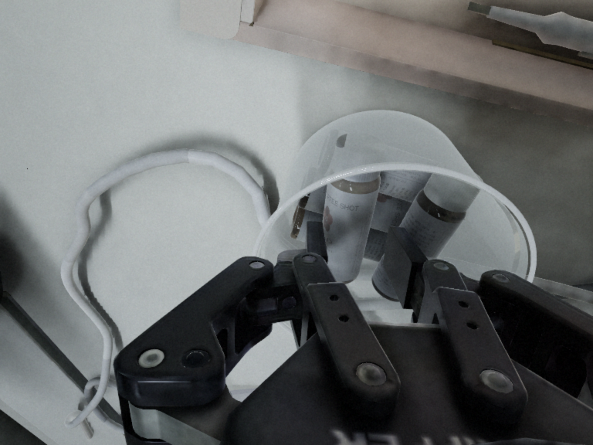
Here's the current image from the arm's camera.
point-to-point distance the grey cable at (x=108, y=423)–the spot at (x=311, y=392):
0.465 meters
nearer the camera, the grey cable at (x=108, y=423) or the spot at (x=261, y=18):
the spot at (x=261, y=18)
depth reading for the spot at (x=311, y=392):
0.074 meters
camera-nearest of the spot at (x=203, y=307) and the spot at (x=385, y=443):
the spot at (x=385, y=443)
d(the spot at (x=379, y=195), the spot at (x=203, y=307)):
0.120 meters
